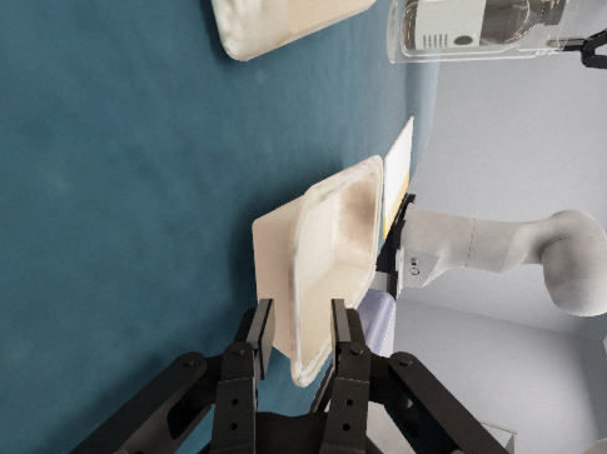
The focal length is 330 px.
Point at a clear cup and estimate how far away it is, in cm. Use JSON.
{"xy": [428, 26], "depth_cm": 36.2}
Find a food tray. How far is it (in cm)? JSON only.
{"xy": [304, 245], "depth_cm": 26.6}
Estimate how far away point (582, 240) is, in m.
0.610
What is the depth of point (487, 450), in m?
0.096
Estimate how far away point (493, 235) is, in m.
0.659
